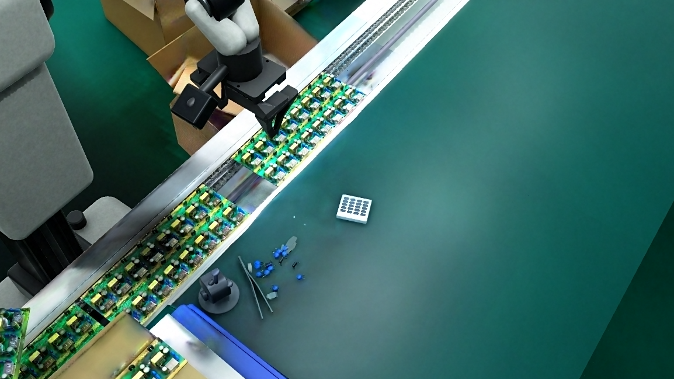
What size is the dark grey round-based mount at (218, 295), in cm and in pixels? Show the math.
Physical size ≈ 6.0 cm
Edge pixels: (206, 273), (228, 311)
Size in pixels = √((228 − 206)² + (311 − 273)²) = 44 px
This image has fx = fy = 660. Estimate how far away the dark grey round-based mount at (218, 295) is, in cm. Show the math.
Distance = focal length × physical size ÷ size in pixels = 660 × 6.0 ÷ 44 = 90.0 cm
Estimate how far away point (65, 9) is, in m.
2.31
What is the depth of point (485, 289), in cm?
89.5
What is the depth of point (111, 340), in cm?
79.6
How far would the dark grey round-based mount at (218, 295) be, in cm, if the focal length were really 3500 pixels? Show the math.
Distance = focal length × physical size ÷ size in pixels = 3500 × 6.0 ÷ 44 = 477.3 cm
